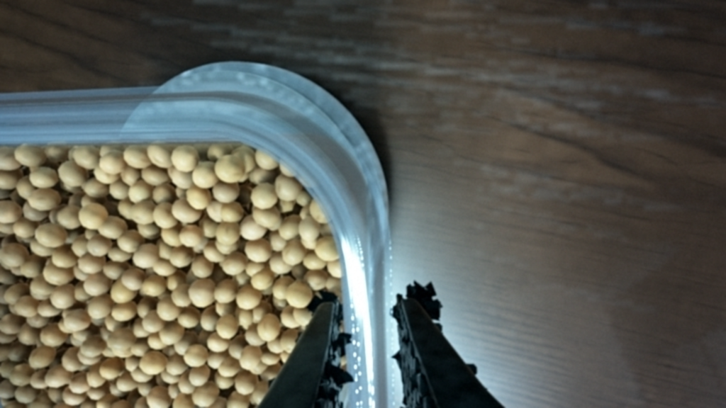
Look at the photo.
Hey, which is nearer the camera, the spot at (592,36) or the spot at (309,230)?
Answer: spot at (309,230)
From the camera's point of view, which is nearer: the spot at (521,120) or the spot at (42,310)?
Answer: spot at (42,310)
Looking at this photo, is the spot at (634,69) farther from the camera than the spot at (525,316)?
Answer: No.
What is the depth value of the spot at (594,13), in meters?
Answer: 0.171
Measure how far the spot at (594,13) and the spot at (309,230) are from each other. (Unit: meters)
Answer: 0.163
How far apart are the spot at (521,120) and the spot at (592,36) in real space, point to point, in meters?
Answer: 0.045
